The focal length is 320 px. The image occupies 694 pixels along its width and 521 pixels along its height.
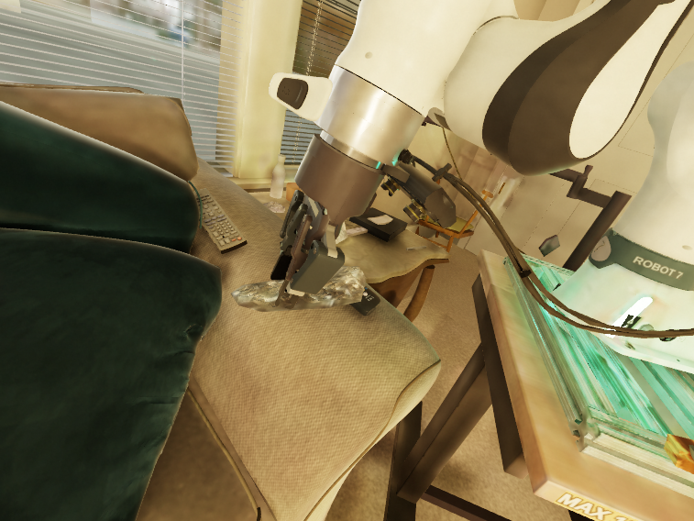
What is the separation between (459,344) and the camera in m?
1.648

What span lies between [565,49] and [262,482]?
0.580 meters

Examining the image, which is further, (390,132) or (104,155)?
(104,155)

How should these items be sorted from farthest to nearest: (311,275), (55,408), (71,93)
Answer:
(71,93), (55,408), (311,275)

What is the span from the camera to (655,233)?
17.13 inches

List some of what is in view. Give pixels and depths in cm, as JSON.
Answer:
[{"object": "clear plastic wrapper", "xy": [259, 298], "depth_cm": 33.5}, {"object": "black box", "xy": [393, 227], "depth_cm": 108.3}, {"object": "remote control", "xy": [220, 232], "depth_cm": 59.0}]

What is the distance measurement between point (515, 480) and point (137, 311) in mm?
1302

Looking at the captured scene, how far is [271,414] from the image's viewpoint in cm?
44.5

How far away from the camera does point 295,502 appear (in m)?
0.438

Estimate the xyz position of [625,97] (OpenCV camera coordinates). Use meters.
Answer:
(0.179, -0.105, 0.207)

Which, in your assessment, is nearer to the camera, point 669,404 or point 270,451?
point 270,451

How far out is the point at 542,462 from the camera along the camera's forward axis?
339 mm

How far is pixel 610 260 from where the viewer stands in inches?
18.73

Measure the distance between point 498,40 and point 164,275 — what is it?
0.454 meters

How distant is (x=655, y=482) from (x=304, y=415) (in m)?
0.403

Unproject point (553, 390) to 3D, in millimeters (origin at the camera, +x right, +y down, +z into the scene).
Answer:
(284, 179, 443)

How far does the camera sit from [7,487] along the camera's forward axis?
1.023 ft

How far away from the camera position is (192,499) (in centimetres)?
42.1
